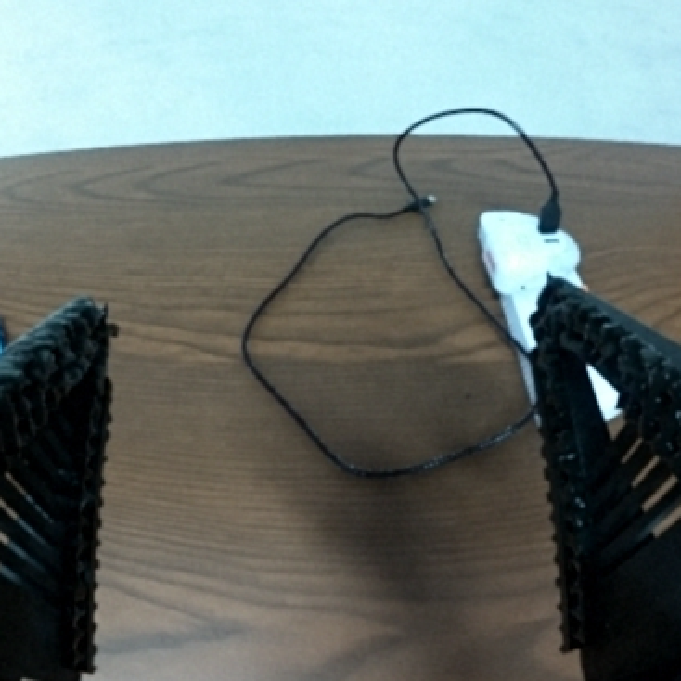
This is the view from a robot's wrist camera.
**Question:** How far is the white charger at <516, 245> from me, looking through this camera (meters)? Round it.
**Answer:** 0.34 meters

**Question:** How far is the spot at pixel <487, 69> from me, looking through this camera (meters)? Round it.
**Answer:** 0.50 meters

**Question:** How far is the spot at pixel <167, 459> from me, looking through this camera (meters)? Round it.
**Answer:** 0.30 meters

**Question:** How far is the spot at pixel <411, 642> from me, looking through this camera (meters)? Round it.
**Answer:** 0.23 meters

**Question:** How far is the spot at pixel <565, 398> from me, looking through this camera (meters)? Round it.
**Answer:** 0.09 meters

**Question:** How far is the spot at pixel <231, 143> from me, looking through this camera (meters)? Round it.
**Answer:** 0.57 meters

